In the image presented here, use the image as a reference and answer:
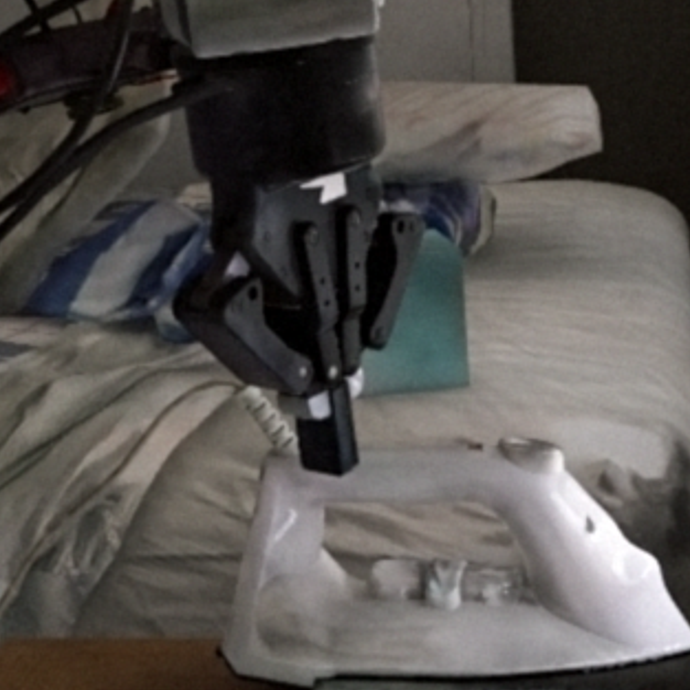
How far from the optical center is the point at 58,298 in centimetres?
170.1

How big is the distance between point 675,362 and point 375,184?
901 millimetres

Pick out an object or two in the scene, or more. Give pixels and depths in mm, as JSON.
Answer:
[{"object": "whitish slab", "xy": [536, 131], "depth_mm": 1782}, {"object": "white clothes iron", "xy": [578, 633], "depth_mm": 901}]

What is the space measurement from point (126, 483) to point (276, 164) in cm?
68.1

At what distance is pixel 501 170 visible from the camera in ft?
5.89

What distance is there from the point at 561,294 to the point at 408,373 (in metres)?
0.40

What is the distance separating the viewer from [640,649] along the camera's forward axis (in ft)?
2.96

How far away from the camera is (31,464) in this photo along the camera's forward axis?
4.328 feet

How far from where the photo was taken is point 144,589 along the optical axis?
1.30 metres

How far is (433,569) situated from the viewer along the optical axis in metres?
0.93

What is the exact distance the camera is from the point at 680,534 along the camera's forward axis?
4.171ft

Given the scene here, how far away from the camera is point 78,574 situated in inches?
50.23

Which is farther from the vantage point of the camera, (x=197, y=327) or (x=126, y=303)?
(x=126, y=303)

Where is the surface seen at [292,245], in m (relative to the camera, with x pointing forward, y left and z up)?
(0.679, 0.020, 0.037)

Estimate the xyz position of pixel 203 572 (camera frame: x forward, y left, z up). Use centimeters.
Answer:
(129.1, 10.0, -16.1)

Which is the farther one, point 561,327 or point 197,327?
point 561,327

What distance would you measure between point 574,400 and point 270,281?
73.4cm
